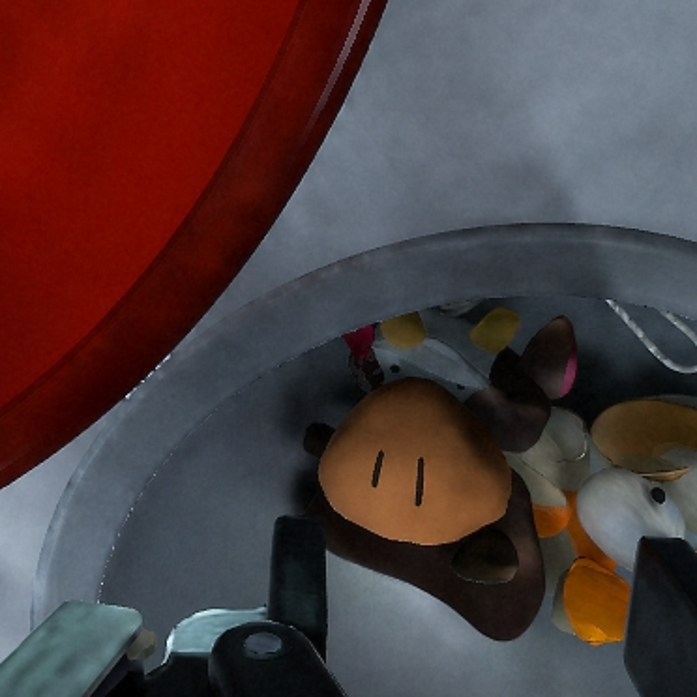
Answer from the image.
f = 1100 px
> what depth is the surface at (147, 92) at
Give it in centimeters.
9.6 cm
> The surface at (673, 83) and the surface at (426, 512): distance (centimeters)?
8.9 cm
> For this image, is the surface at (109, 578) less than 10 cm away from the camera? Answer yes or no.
no
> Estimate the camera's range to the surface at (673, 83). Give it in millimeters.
158 mm
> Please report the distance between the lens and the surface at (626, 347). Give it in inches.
8.9 in
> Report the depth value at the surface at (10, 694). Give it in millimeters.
101 mm
